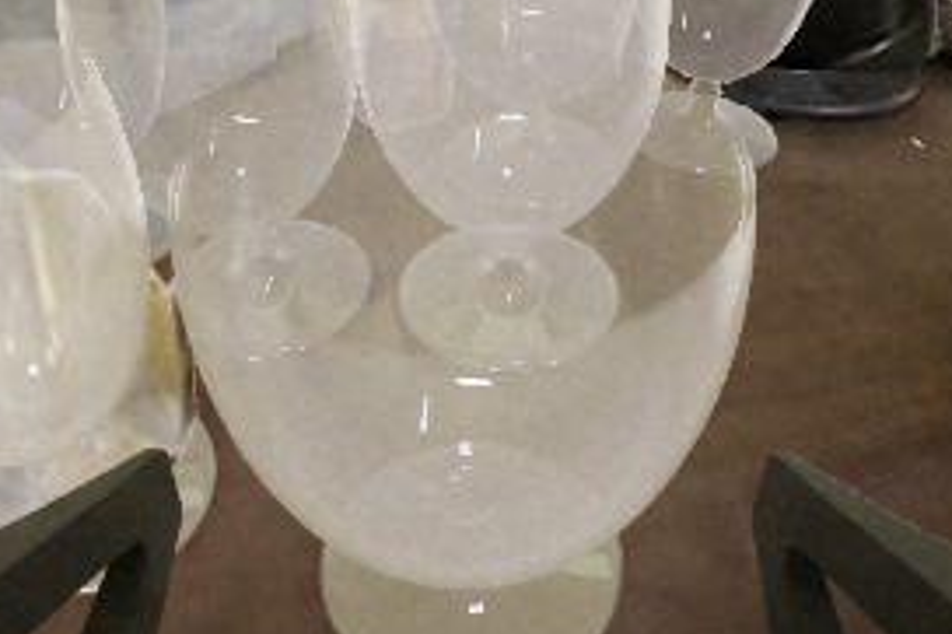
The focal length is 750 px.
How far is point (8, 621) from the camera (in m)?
0.064
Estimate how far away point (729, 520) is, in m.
0.156
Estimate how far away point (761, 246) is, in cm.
23.5
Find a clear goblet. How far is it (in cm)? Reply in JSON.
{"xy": [470, 380], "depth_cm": 6.4}
